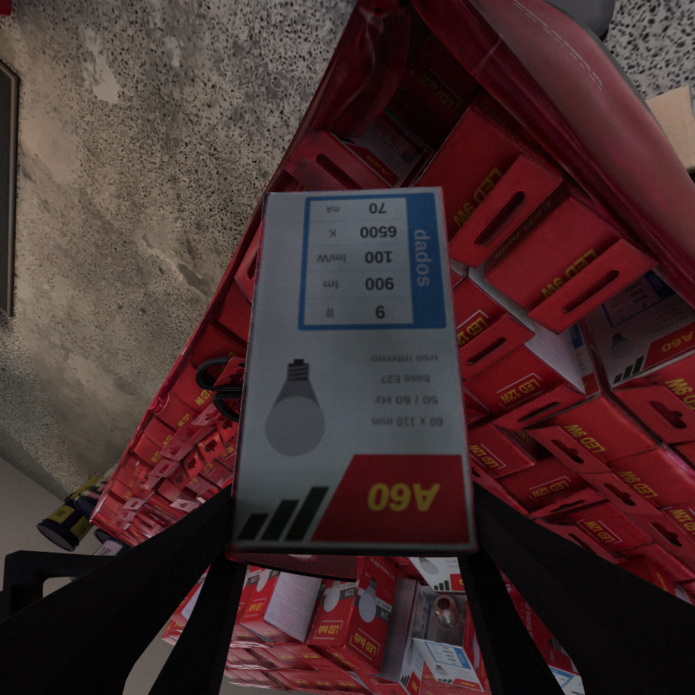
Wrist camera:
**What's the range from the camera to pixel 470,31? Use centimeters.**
approx. 15.7 cm

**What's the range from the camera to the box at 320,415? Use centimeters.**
approx. 9.8 cm

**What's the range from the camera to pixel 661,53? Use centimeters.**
approx. 80.0 cm

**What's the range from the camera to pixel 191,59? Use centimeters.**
approx. 112.4 cm

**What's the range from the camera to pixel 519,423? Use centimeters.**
approx. 27.0 cm

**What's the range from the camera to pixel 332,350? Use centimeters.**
approx. 10.4 cm

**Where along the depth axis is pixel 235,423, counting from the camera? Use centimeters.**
approx. 36.8 cm

